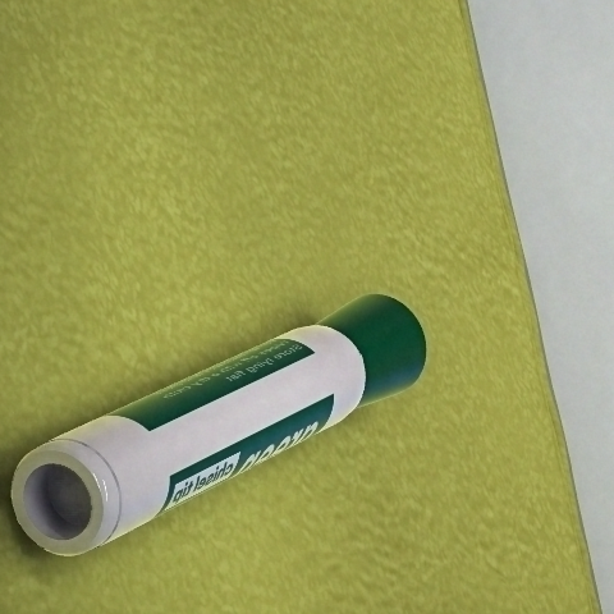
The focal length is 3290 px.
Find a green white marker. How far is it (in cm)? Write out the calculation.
Location: (97, 484)
Endpoints: (164, 387), (213, 487)
Size in the image = sqrt((213 - 164)^2 + (487 - 387)^2) = 111 px
Actual size: about 1.8 cm
Distance from the camera = focal length * actual size / size in the image = 3290 * 1.8 / 111 = 53.4 cm
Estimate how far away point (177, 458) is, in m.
0.53
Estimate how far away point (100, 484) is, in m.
0.51
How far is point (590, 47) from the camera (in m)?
0.77
